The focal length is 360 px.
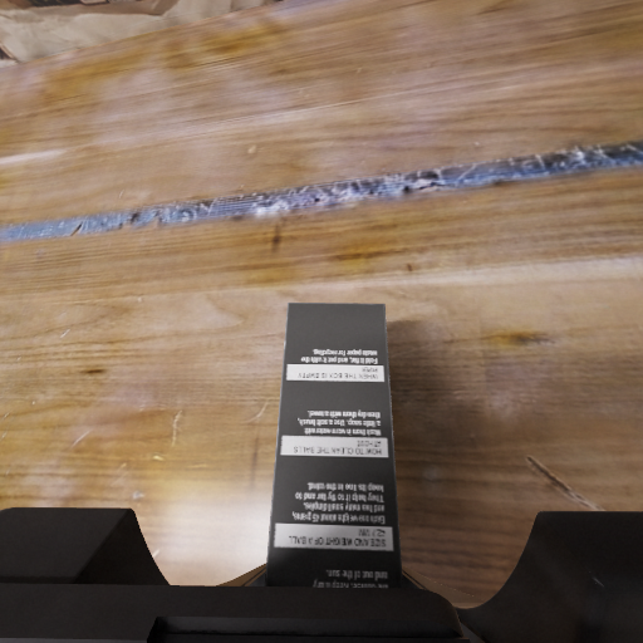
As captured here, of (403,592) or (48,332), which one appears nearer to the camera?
(403,592)

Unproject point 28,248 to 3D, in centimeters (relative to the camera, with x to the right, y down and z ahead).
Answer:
(-27.2, -6.8, 33.3)

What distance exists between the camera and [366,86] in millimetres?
312

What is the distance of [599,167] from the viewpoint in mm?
237

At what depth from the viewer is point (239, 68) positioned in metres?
0.361

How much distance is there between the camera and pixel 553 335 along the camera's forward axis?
20.6cm

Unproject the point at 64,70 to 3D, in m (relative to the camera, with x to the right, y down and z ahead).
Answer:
(-0.311, -0.304, 0.436)

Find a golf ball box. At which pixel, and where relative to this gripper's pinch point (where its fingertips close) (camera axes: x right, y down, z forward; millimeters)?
(342, 357), offset (5, -82, 9)

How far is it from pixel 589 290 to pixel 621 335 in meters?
0.030

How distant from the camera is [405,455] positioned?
0.657ft

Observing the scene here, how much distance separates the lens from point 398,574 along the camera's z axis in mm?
113

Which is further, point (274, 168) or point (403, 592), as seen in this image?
point (274, 168)

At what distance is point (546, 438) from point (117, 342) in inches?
11.35

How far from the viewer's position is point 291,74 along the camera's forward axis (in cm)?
34.0

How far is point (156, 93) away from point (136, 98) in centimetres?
2.4

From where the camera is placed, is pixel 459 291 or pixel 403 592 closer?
pixel 403 592

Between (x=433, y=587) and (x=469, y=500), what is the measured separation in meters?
0.102

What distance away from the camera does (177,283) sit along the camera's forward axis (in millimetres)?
279
